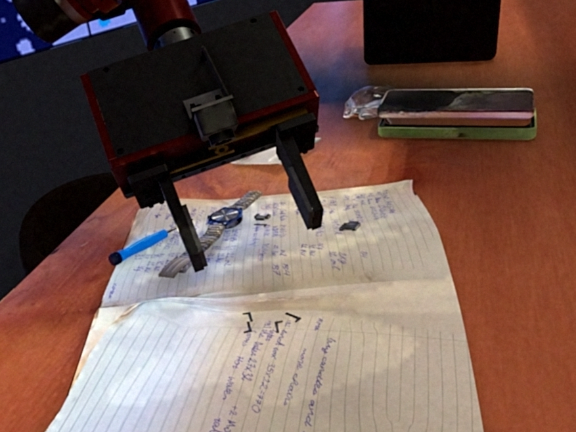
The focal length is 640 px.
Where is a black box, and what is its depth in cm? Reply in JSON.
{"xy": [420, 4], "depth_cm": 90.6}
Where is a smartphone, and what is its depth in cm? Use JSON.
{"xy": [447, 109], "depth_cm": 67.7}
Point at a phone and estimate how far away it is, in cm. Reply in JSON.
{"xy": [499, 123], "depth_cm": 66.4}
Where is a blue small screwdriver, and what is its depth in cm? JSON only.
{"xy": [147, 243], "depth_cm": 52.5}
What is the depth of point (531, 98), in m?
0.678
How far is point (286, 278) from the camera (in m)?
0.455
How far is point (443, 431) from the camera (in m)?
0.308
